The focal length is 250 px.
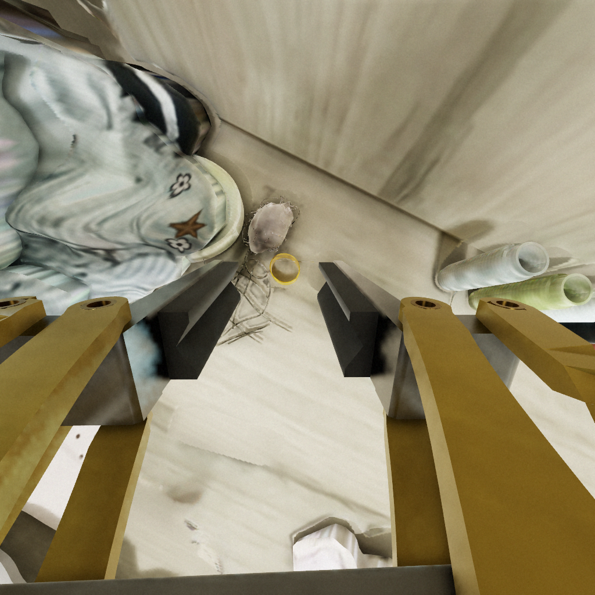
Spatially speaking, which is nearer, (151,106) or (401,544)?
(401,544)

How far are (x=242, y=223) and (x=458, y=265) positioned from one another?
130mm

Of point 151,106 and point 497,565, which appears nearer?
point 497,565

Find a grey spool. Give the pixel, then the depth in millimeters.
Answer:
[506, 268], 108 millimeters

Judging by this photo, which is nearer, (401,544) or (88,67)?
(401,544)

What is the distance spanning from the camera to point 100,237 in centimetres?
10.9

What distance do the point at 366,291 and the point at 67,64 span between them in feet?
0.57

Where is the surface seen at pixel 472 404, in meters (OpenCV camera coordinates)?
(0.018, 0.011, 0.025)

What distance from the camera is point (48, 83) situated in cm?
11.4

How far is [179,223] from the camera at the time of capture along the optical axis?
0.405ft

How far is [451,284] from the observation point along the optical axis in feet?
0.48

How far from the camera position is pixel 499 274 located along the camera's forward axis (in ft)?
0.37

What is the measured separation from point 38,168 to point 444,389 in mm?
173

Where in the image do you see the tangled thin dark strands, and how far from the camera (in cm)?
(250, 333), 14.8 cm

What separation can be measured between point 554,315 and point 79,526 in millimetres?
193

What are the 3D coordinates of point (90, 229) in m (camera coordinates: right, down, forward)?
(-0.089, -0.029, 0.106)

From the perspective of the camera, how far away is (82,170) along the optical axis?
0.402 feet

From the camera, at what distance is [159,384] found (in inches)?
2.46

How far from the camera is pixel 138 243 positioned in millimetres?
121
